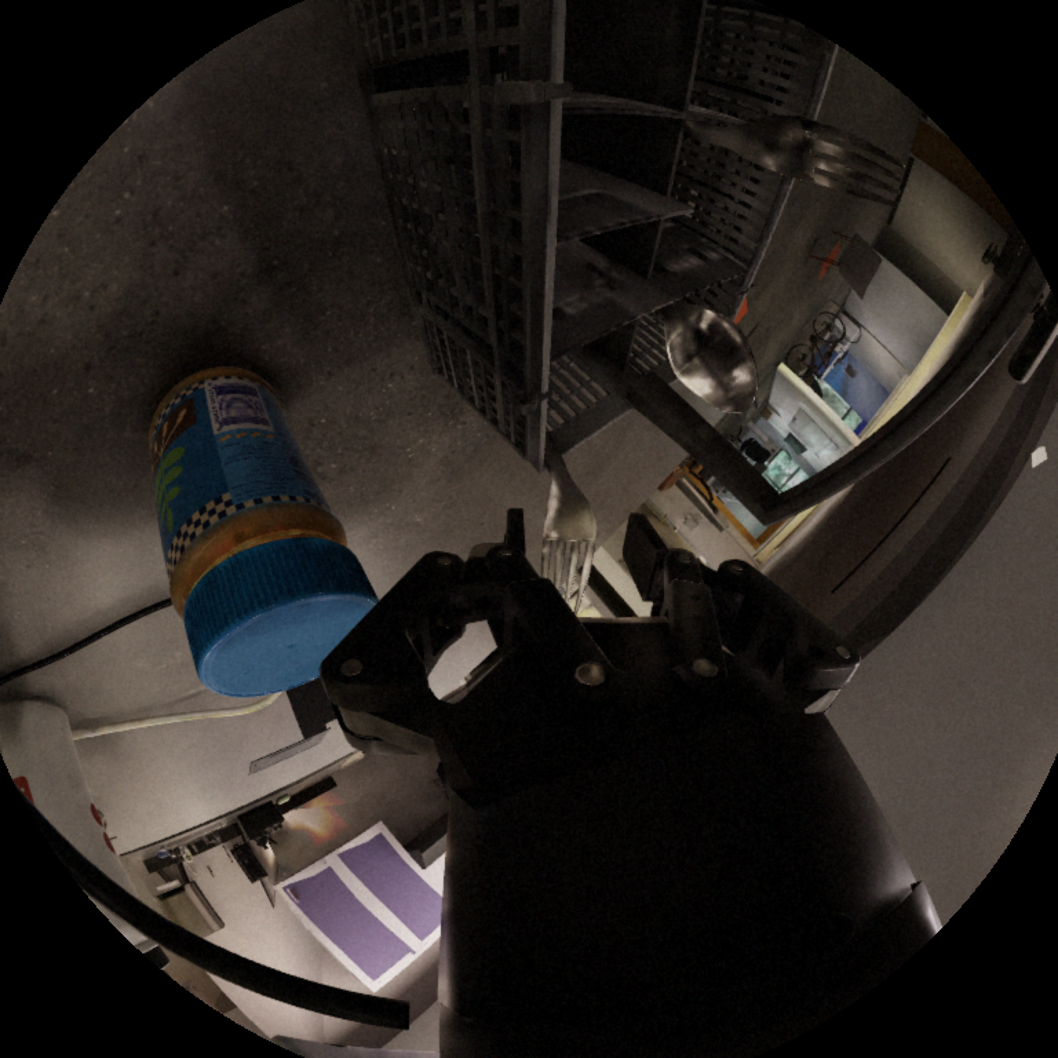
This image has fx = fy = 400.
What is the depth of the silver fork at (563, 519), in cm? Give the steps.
True span ≈ 2.2 cm
Opposite edges: (544, 519), (596, 520)
Apparent span = √((596 - 544)² + (520 - 519)²) = 52 px
Depth = focal length × true span / apparent span = 400 × 2.2 / 52 = 16.9 cm
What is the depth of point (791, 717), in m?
0.041
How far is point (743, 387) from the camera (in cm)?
13.9
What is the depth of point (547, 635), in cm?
8.2
